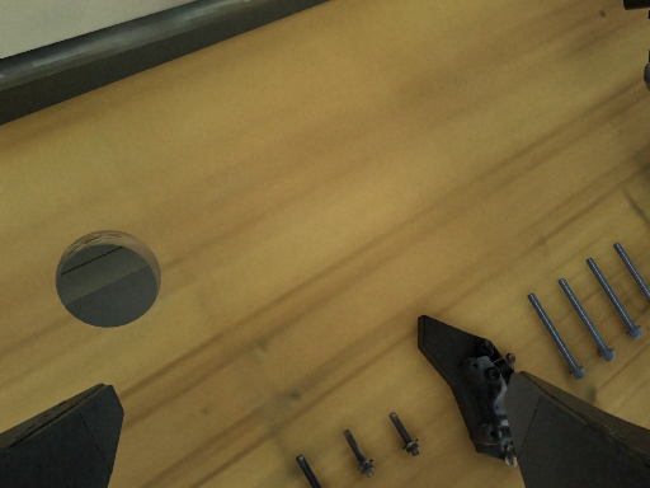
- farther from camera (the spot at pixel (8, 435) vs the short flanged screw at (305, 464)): short flanged screw at (305, 464)
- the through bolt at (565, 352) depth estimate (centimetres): 41
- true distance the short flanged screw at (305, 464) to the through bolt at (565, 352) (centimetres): 18
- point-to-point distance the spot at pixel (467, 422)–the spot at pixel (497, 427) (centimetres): 2
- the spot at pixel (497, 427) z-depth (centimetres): 37
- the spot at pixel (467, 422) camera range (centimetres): 38
